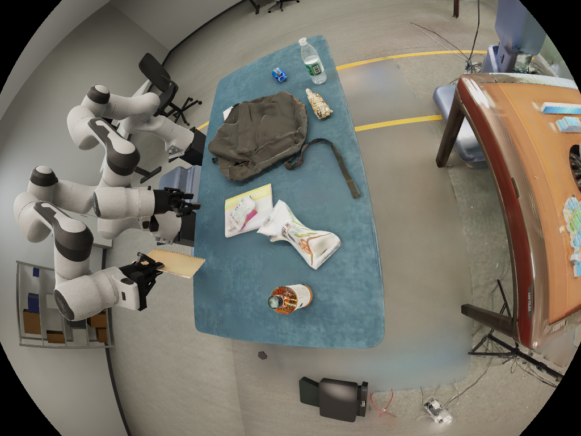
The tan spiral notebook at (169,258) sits 64.0 centimeters from the camera.
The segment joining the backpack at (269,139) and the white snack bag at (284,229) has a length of 38.0 centimeters.
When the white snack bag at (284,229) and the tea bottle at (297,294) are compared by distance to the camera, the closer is the tea bottle.
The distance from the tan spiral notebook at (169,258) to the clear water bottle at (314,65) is 87.1 centimeters.
